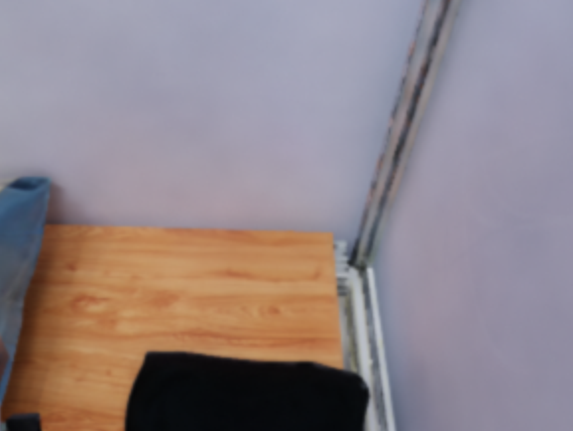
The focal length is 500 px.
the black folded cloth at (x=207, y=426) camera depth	22.0 inches.
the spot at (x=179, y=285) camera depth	28.0 inches.
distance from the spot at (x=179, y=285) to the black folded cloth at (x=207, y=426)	8.7 inches.
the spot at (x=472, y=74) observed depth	19.7 inches.
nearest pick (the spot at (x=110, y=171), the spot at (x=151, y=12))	The spot at (x=151, y=12).
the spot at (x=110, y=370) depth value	23.8 inches.
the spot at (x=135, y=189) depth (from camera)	28.8 inches.
